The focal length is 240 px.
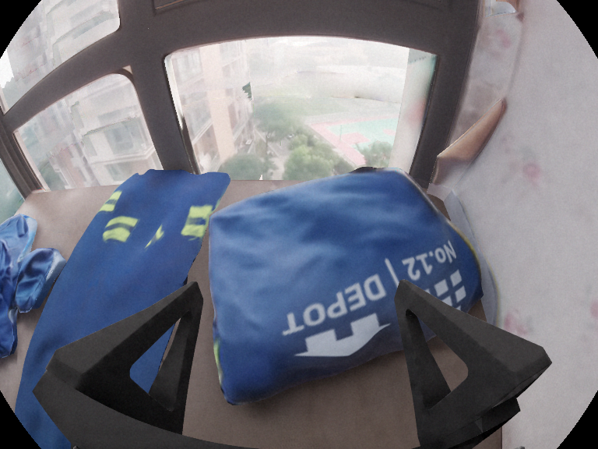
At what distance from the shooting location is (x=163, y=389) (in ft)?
0.238

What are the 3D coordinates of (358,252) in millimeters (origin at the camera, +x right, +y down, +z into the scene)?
(68, 33, 264)

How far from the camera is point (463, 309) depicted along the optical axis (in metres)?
0.226

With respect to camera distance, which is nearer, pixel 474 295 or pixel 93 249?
pixel 474 295

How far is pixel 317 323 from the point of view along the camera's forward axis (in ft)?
0.675

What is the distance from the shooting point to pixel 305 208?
314 mm

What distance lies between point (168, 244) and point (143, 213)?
0.120 meters

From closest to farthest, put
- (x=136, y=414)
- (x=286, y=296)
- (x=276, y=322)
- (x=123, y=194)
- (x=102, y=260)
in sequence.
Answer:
1. (x=136, y=414)
2. (x=276, y=322)
3. (x=286, y=296)
4. (x=102, y=260)
5. (x=123, y=194)

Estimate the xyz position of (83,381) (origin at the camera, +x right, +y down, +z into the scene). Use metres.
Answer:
(-0.053, 0.039, 0.031)

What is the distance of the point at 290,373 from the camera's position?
0.206m

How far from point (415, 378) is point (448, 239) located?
0.242 metres

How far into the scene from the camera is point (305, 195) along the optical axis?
328 mm

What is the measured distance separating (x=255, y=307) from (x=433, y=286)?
19.2 cm

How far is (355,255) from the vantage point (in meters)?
0.263

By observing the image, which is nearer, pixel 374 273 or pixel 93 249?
pixel 374 273

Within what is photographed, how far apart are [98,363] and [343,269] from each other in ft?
0.776

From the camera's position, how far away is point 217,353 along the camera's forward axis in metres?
0.199
